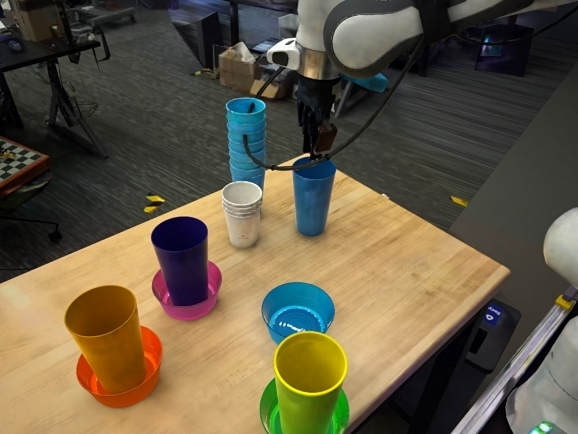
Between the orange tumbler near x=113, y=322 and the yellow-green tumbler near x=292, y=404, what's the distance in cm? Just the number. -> 29.9
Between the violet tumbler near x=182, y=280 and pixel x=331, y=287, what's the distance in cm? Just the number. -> 27.9
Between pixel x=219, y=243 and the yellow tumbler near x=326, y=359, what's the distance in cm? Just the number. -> 41.6
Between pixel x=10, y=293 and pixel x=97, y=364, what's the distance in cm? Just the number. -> 33.2
